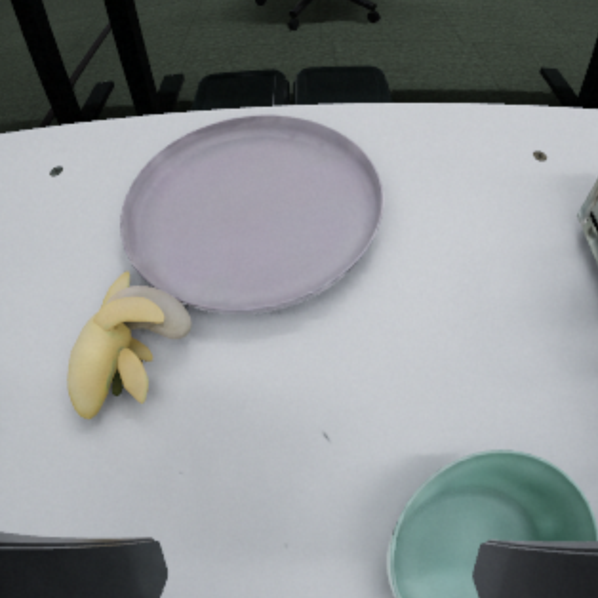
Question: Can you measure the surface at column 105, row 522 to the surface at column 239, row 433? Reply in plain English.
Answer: Estimated: 12.9 cm.

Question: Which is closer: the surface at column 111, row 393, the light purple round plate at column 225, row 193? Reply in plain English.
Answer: Pretty sure it's the surface at column 111, row 393.

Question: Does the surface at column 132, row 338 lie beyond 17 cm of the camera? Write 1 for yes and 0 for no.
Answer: 1

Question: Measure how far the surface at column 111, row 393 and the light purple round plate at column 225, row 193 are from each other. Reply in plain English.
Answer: About 23.8 cm.

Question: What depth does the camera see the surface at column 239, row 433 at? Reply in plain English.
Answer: About 36.3 cm from the camera.

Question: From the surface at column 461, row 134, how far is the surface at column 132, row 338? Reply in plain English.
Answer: Best guess: 43.7 cm.

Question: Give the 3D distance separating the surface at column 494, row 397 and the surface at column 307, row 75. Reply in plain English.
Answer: Estimated: 127.6 cm.

